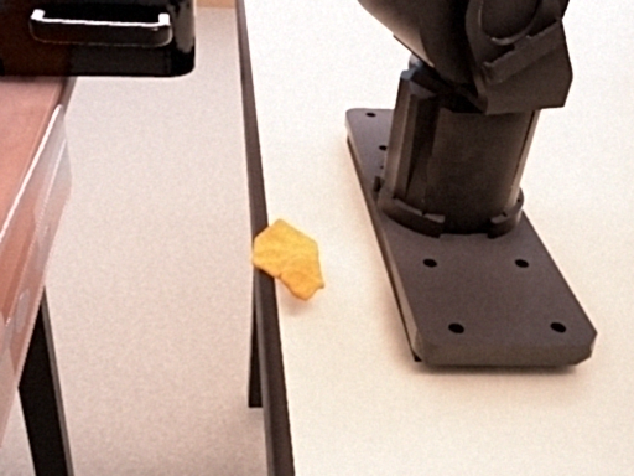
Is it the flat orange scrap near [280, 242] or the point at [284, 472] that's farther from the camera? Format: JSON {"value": "flat orange scrap near [280, 242]"}
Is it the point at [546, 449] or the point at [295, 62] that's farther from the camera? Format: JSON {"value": "point at [295, 62]"}
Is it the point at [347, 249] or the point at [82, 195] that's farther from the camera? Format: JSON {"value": "point at [82, 195]"}
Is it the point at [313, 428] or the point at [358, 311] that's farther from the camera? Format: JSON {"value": "point at [358, 311]"}
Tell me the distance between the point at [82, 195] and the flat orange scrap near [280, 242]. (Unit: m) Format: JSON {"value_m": 1.456}
